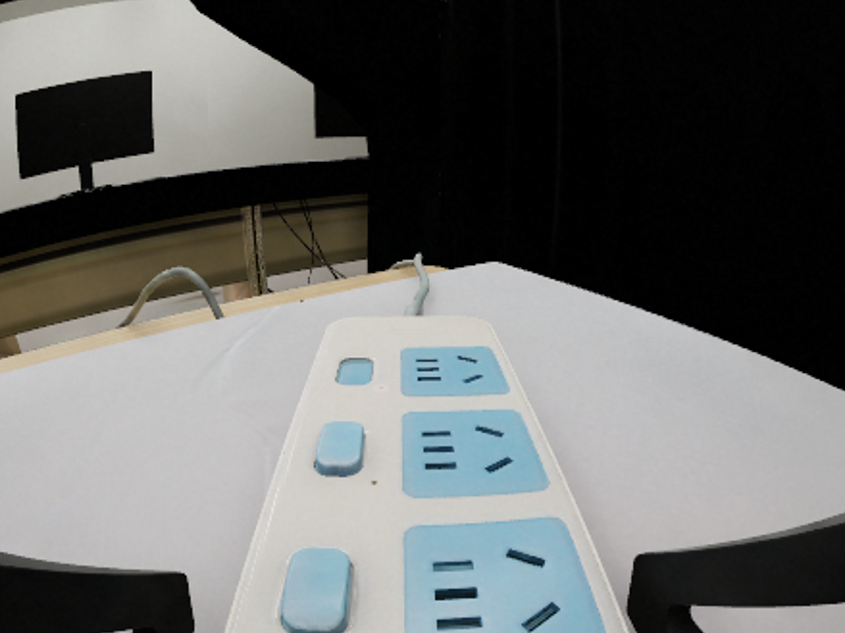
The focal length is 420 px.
To line the gripper up with the grey cable, it needs to move 15 centimeters to the left.
Relative to the gripper's fingertips, point column 597, row 478 is positioned 7 centimeters to the right, 1 centimeter up and 6 centimeters forward.
Relative to the gripper, point column 345, row 333 is on the left.
Relative to my fingers, point column 74, row 422 is on my left.
The grey cable is at a depth of 30 centimeters.
Moving straight along its axis, the tool tip reaches the level of point column 74, row 422 after 8 centimeters.
